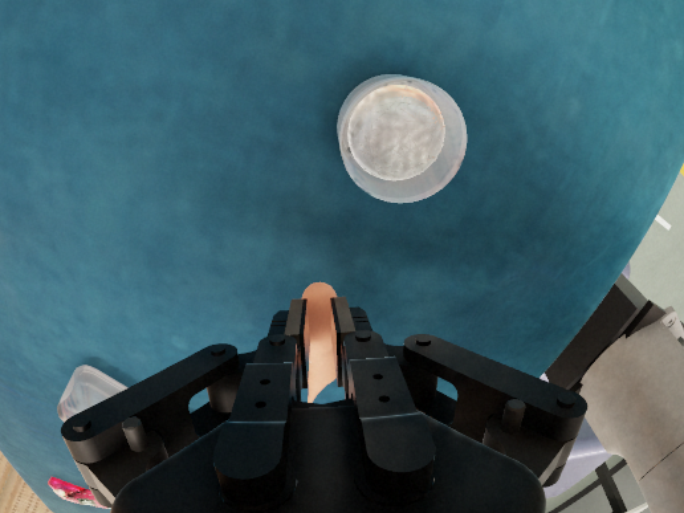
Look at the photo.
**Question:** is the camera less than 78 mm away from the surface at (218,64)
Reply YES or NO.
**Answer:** NO

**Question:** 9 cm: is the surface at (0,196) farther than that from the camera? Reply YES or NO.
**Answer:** YES

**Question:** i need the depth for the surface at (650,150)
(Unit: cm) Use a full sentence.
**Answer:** The range from the camera to the surface at (650,150) is 20.9 cm.

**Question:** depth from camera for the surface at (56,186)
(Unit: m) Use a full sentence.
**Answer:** The surface at (56,186) lies at roughly 0.187 m from the camera.

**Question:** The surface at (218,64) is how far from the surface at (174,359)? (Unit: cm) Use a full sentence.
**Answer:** The distance of the surface at (174,359) from the surface at (218,64) is about 22.9 cm.

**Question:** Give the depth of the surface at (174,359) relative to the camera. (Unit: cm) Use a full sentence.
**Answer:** From the lens, the surface at (174,359) is about 27.6 cm away.

